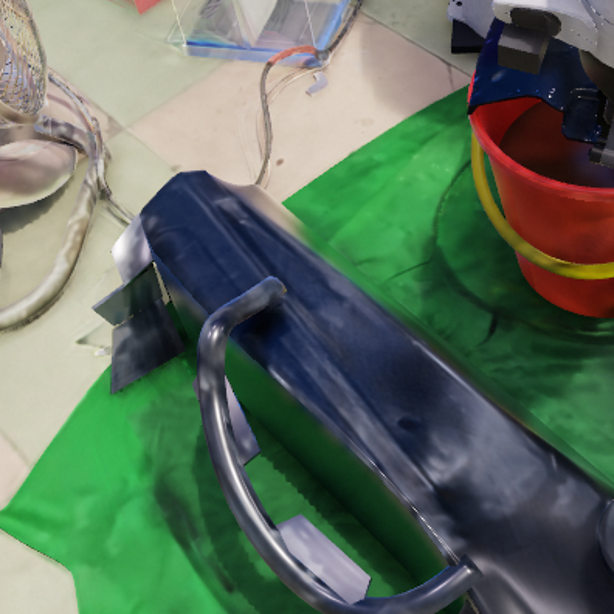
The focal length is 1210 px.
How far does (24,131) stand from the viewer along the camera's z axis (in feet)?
4.321

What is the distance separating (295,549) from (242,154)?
520 millimetres

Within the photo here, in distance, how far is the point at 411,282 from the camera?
1091mm

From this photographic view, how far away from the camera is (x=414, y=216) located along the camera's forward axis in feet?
3.739

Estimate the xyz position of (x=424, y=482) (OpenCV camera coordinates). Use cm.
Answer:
(7.9, 11.8, 81.9)

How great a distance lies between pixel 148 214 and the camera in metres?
1.025

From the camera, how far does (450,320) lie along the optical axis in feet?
3.470

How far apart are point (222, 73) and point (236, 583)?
0.607 metres

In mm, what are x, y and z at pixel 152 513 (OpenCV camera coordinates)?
(-123, 166, 990)

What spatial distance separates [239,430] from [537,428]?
0.758 feet

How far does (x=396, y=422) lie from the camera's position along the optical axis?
84.9 cm

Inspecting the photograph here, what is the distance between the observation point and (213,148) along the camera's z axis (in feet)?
4.106

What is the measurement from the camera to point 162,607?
938mm

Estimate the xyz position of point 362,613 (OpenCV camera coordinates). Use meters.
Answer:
(0.036, 0.200, 0.802)

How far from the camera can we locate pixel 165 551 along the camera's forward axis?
3.173ft
